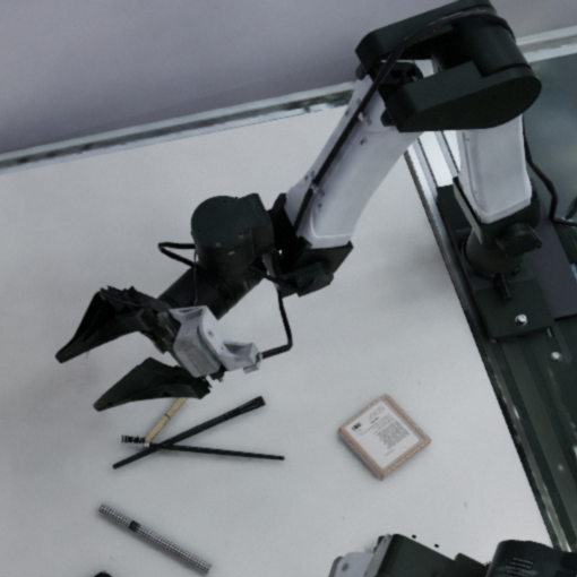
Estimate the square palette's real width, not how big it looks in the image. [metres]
0.07
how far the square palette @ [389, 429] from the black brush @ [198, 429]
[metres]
0.20
